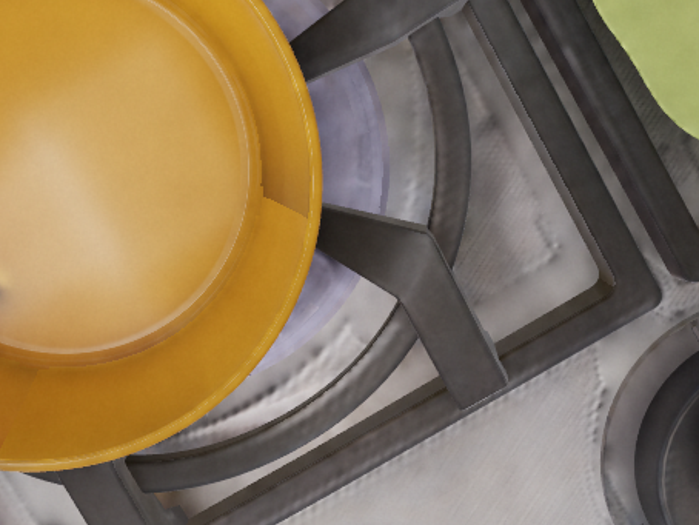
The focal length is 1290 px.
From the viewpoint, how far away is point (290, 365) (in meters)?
0.235

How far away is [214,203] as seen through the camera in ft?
0.686

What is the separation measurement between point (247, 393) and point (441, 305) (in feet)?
0.143

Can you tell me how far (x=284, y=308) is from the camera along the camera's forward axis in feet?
0.595

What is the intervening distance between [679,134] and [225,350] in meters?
0.093

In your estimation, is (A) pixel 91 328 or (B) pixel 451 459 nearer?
(A) pixel 91 328

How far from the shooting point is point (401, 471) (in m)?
0.238

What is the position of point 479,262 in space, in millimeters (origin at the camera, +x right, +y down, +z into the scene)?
(23, 0, 232)

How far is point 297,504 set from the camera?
228 mm

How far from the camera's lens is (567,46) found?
21.6 centimetres

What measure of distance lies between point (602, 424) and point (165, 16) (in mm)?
107

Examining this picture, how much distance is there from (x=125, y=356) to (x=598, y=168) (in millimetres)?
89

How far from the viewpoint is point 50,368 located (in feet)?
0.692

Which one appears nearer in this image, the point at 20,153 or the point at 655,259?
the point at 20,153

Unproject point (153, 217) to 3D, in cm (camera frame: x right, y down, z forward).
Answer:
(-3.2, -0.7, 20.9)

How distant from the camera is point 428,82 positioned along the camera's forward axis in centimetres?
21.4

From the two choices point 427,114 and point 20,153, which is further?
point 427,114

